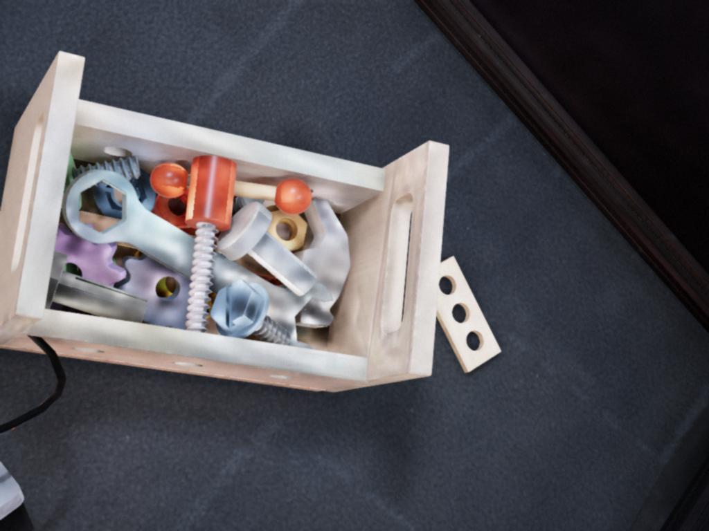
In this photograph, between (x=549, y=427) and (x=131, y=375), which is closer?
(x=131, y=375)

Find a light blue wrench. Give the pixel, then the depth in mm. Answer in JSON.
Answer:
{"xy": [177, 254], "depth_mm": 580}

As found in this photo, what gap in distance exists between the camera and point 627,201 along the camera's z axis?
76.6cm

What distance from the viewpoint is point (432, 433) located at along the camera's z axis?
688mm

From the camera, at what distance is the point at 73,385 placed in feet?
1.972

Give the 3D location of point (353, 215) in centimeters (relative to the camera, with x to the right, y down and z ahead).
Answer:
(-0.1, -3.0, 65.1)

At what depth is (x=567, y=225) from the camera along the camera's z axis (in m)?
0.757

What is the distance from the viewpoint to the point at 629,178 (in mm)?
773

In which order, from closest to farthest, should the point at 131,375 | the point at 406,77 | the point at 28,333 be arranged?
the point at 28,333 → the point at 131,375 → the point at 406,77

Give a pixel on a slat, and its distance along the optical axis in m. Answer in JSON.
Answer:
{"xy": [464, 296], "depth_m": 0.707}

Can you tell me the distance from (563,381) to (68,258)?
1.114ft

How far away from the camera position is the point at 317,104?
0.692 meters

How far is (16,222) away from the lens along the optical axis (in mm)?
524

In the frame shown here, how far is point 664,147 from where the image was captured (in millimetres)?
719

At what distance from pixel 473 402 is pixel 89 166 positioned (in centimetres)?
28.3

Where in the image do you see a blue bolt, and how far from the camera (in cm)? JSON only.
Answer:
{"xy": [232, 315], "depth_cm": 57.0}

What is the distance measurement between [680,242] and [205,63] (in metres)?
0.351

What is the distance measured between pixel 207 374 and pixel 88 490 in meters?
0.089

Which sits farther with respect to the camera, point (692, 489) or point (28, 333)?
point (692, 489)

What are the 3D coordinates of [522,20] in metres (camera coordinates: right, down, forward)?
(0.109, -0.159, 0.718)

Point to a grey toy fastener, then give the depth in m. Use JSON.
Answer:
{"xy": [239, 236], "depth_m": 0.572}
